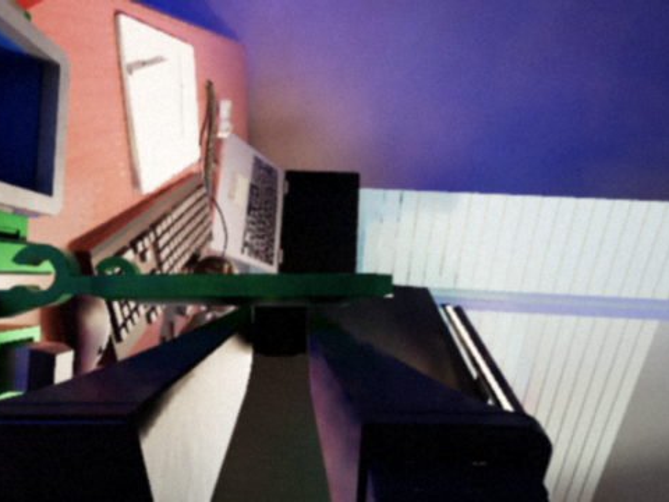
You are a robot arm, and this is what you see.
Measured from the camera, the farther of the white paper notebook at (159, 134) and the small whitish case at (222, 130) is the small whitish case.
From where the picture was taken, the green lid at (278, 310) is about 5.0 inches away.
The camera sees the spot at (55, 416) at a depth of 2.3 inches.
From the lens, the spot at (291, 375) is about 30.0 inches away.
